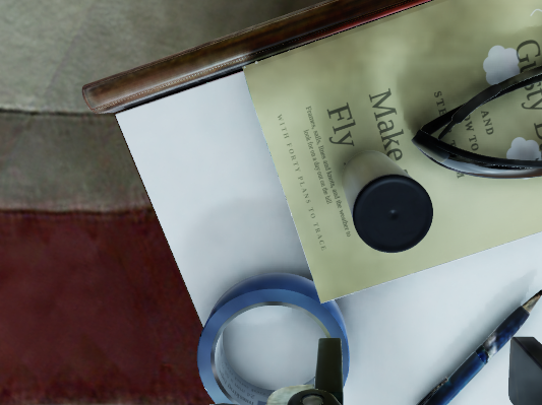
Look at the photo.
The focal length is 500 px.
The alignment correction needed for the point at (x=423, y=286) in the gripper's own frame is 1.2 inches right and 0.9 inches down.
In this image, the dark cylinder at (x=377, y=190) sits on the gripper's left.
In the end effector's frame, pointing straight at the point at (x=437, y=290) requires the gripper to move down.
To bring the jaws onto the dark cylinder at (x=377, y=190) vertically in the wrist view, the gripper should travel 2.1 inches up.
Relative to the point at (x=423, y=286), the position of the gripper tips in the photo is lower.
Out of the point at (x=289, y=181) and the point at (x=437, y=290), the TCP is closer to the point at (x=289, y=181).
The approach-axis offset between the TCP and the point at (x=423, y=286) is 6.3 inches.
